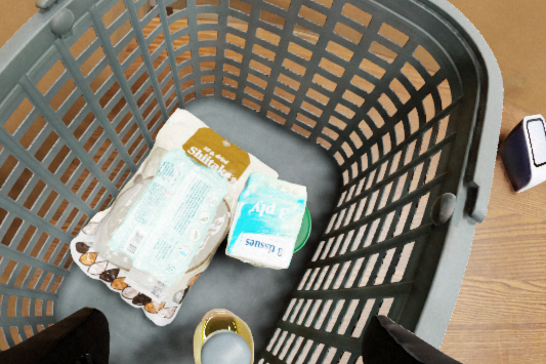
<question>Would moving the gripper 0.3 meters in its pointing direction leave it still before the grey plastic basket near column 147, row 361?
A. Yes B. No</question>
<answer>B</answer>
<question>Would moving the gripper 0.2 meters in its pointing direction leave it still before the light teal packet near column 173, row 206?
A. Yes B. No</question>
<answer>A</answer>
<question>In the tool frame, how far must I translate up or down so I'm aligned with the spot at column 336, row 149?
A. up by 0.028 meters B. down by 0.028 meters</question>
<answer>B</answer>
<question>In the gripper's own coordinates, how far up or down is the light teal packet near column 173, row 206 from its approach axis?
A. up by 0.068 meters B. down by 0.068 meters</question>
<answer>B</answer>
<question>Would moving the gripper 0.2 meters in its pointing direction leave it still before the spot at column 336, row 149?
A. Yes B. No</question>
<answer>A</answer>
